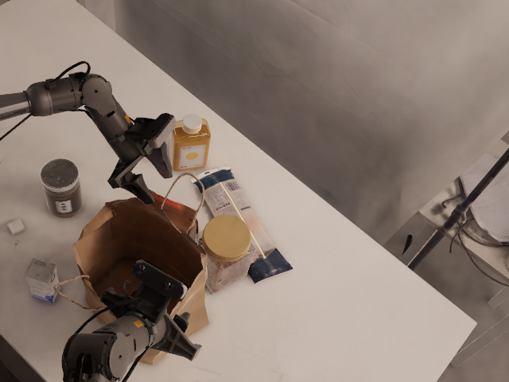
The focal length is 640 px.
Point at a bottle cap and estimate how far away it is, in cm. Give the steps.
Location: (193, 119)
Endpoints: (182, 123), (201, 123)
Apparent span = 201 − 182 = 19 px
Physical span ≈ 4.1 cm
Depth = focal length × physical span ÷ apparent span = 640 × 4.1 ÷ 19 = 138.1 cm
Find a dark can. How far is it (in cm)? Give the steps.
Location: (63, 179)
Endpoints: (39, 174), (79, 174)
Apparent span = 79 − 39 = 40 px
Physical span ≈ 7.7 cm
Depth = focal length × physical span ÷ apparent span = 640 × 7.7 ÷ 40 = 123.2 cm
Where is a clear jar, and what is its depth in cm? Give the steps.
Location: (220, 244)
Endpoints: (202, 238), (251, 238)
Apparent span = 251 − 202 = 49 px
Physical span ≈ 9.5 cm
Depth = focal length × physical span ÷ apparent span = 640 × 9.5 ÷ 49 = 124.1 cm
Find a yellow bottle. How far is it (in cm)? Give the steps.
Location: (184, 144)
Endpoints: (170, 144), (209, 144)
Apparent span = 209 − 170 = 39 px
Physical span ≈ 8.8 cm
Depth = focal length × physical span ÷ apparent span = 640 × 8.8 ÷ 39 = 144.4 cm
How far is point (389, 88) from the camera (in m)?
1.60
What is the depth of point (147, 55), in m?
2.27
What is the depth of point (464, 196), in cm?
171.3
